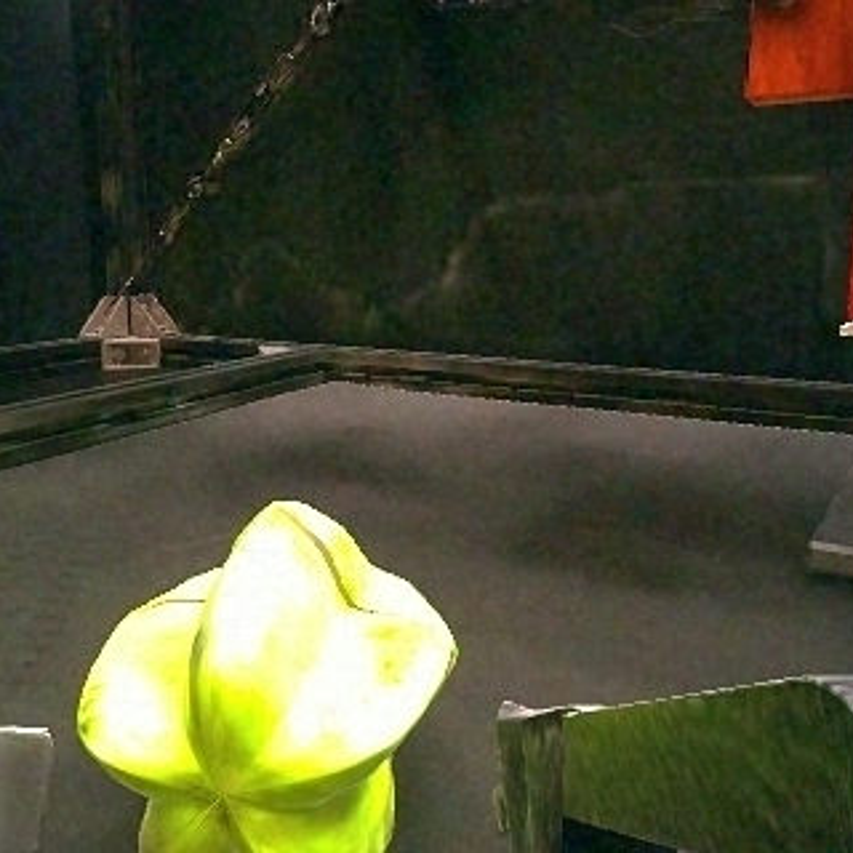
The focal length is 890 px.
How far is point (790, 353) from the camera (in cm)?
42.4
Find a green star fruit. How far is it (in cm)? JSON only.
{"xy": [182, 699], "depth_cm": 10.7}
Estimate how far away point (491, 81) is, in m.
0.471
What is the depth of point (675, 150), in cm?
43.1
